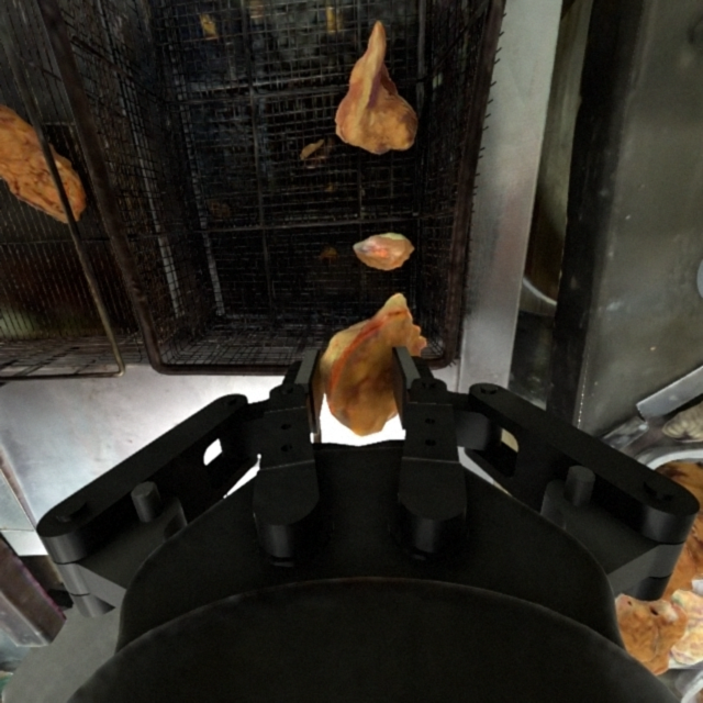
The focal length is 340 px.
1. Please tell me the depth of the fried chicken at <360, 358> as seen from the camera. Answer in mm.
142
2. How far off is the dark wire fryer basket at <494, 10> from whoever took this picture? Answer in mm.
195
3. Need depth of the chicken nugget at <377, 254> from the camera. Answer in mm.
326
